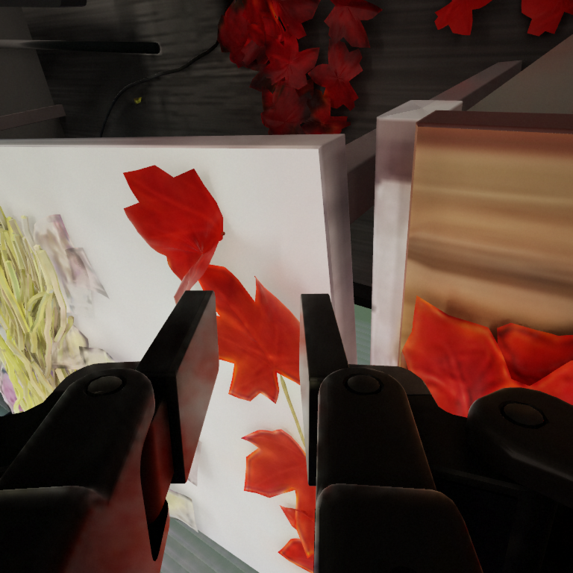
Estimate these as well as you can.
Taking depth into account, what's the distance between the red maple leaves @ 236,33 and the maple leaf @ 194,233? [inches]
About 34.7 inches
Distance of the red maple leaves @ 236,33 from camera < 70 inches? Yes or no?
Yes
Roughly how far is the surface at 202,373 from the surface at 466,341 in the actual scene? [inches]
About 4.8 inches
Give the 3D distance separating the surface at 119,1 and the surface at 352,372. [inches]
About 56.8 inches
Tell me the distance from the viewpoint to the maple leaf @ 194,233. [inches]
About 9.5 inches
